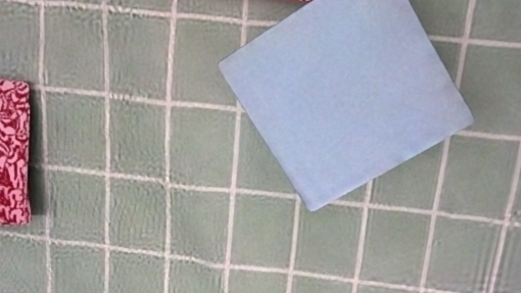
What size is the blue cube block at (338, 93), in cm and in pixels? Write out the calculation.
True size: about 7.0 cm
Edge pixels: (264, 140), (428, 38)
Apparent size = sqrt((428 - 264)^2 + (140 - 38)^2) = 193 px
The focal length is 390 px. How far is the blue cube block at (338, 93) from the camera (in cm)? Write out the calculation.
Distance from the camera = focal length * true size / apparent size = 390 * 7.0 / 193 = 14.1 cm
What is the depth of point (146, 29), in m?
0.206
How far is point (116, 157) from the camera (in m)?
0.227
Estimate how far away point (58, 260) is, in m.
0.243
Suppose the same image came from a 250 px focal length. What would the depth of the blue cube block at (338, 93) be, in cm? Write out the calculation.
Distance from the camera = focal length * true size / apparent size = 250 * 7.0 / 193 = 9.1 cm
